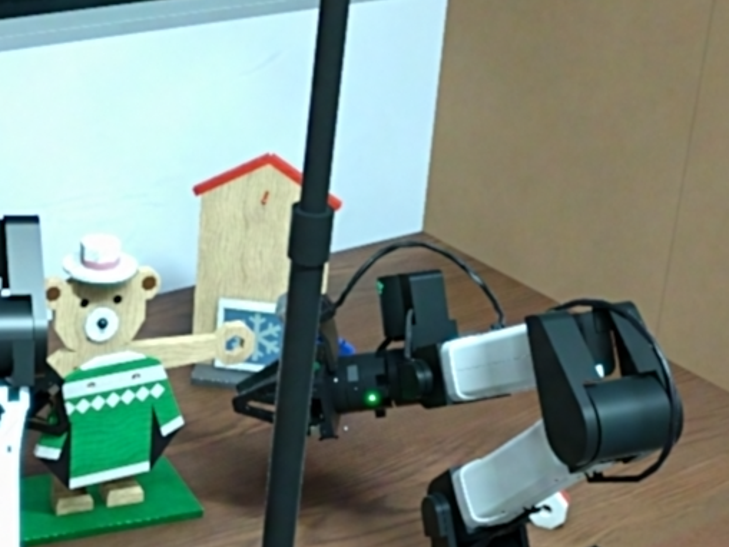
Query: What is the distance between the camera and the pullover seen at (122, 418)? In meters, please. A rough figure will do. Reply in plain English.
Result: Looks like 1.8 m.
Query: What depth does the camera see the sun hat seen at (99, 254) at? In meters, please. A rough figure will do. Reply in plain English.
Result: Maybe 1.7 m.
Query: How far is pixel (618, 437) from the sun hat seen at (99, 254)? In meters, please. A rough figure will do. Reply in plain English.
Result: Looks like 0.6 m.
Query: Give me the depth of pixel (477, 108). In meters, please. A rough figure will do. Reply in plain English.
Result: Around 2.5 m.
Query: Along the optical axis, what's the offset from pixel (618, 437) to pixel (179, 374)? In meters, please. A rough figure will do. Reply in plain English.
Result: It's 0.7 m farther away.
